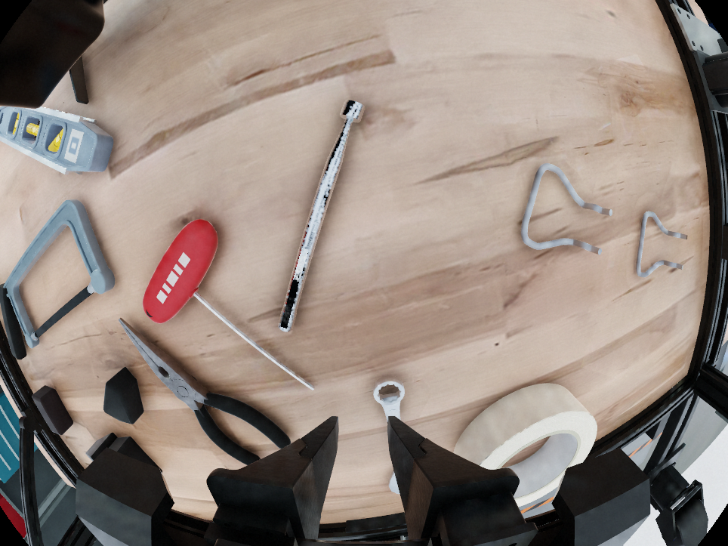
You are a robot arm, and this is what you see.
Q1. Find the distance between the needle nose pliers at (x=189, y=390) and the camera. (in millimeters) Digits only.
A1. 169

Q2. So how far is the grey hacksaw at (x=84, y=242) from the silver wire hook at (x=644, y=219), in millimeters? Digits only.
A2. 414

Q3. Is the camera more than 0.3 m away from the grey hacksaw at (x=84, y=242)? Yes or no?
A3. No

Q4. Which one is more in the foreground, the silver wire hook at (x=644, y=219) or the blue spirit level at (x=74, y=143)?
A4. blue spirit level

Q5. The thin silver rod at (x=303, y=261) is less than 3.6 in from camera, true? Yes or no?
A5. No

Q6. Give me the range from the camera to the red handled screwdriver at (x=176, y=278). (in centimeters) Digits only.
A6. 14.7

